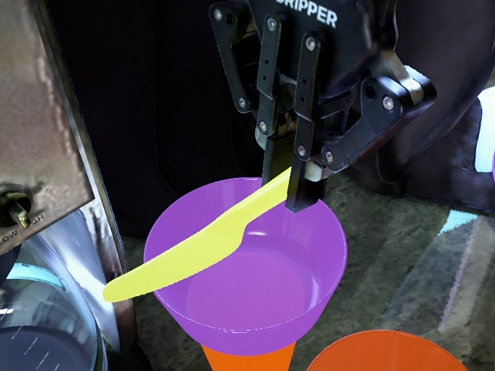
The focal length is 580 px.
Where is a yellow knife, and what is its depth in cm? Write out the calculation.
Position in the image: (159, 273)
Endpoints: (117, 301), (287, 193)
Apparent size = √((287 - 117)² + (301 - 193)²) = 201 px
True size ≈ 10.7 cm
Distance = focal length · true size / apparent size = 580 · 10.7 / 201 = 30.9 cm
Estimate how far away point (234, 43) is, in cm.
30.9
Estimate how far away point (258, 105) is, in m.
0.32
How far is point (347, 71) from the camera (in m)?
0.26
